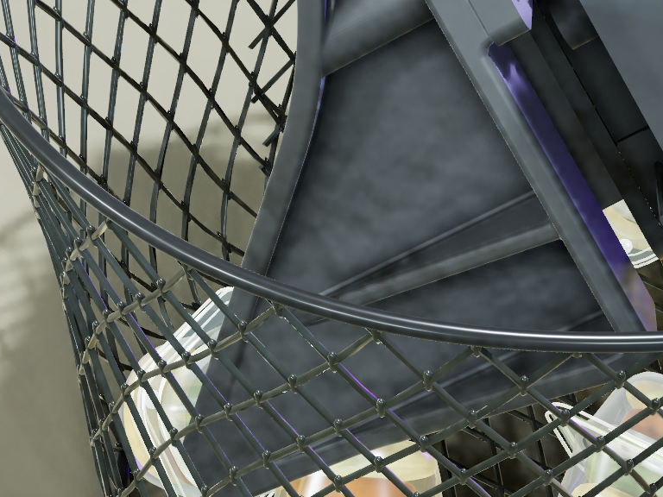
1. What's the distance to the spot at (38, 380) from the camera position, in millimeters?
Roughly 426 millimetres
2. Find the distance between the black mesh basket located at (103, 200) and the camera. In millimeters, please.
Roughly 296 millimetres
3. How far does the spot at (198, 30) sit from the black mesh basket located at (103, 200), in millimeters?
Roughly 216 millimetres
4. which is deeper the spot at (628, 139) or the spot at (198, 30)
The spot at (198, 30)
